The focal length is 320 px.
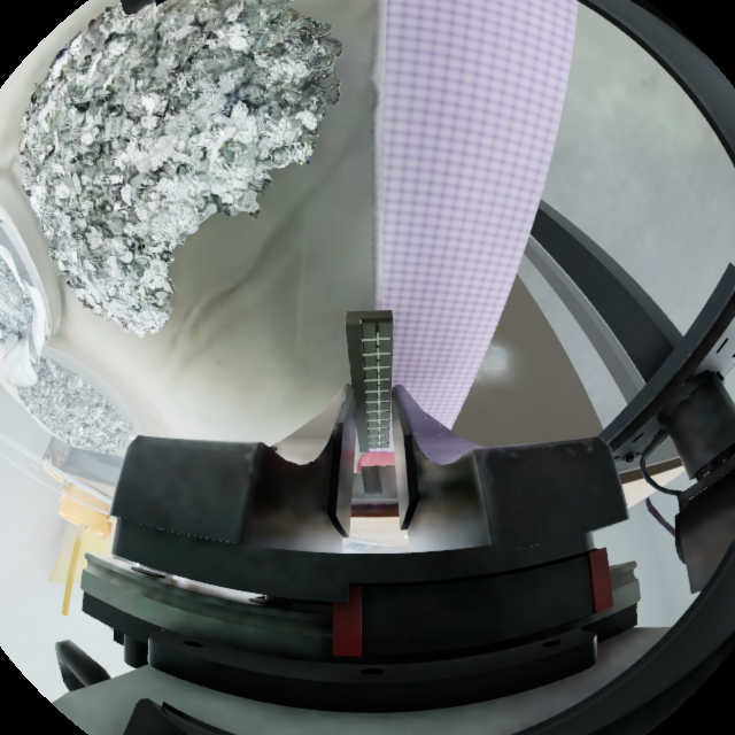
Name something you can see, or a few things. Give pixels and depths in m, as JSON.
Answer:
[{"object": "dark narrow bar", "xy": [360, 329], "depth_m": 0.111}]

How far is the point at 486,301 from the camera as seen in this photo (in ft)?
0.384

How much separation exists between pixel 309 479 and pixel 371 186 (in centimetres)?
8.2

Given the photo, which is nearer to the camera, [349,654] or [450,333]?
[349,654]

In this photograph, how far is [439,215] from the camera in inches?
3.62

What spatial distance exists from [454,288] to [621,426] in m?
0.216

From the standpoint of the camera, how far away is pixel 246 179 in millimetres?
79

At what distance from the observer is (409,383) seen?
15.3 centimetres

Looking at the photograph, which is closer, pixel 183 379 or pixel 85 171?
pixel 85 171

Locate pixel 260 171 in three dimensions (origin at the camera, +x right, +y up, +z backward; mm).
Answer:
(-31, 57, -77)

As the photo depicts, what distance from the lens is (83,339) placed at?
12.5 centimetres

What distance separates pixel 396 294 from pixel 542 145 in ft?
0.245

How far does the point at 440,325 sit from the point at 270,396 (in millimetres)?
93

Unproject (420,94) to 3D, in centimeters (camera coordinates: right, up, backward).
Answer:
(1.5, 7.5, -6.4)

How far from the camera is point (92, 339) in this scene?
126mm

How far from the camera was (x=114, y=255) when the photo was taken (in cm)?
8.8

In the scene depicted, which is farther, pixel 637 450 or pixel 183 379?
pixel 637 450

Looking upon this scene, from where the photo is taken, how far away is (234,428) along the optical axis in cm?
18.5
